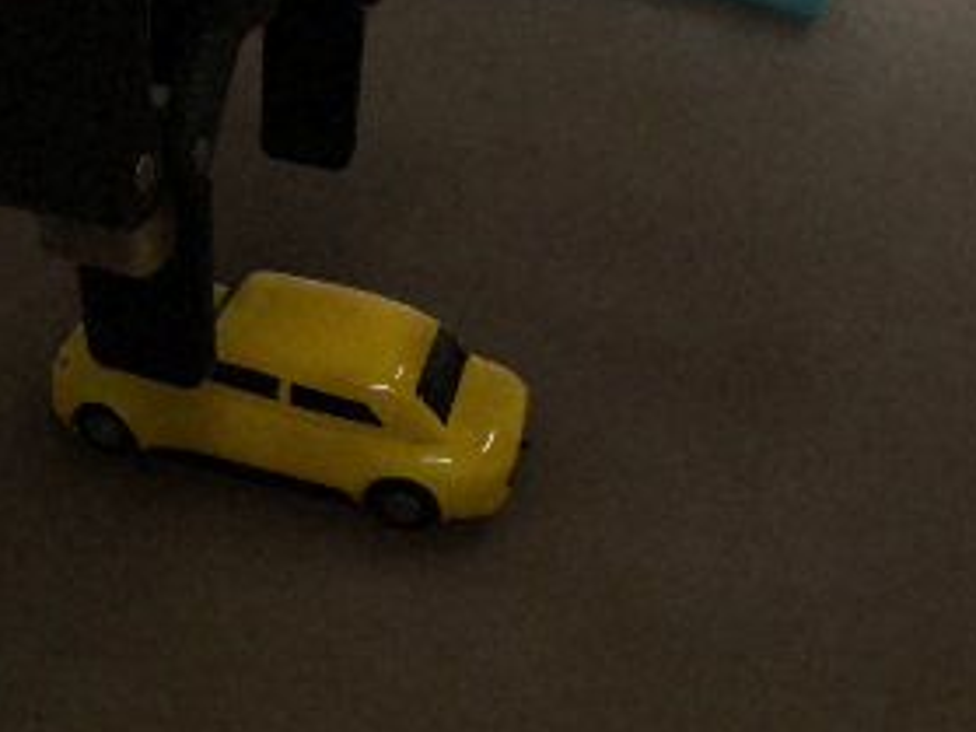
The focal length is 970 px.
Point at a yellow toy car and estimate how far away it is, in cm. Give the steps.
Position in the image: (330, 436)
Edges: (269, 486), (322, 284)
Size in pixels = √((322 − 269)² + (486 − 284)²) = 209 px
Real size ≈ 4.5 cm
Distance = focal length × real size ÷ size in pixels = 970 × 4.5 ÷ 209 = 20.9 cm
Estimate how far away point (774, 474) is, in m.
0.225
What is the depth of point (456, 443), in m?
0.197
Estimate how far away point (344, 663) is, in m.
0.172
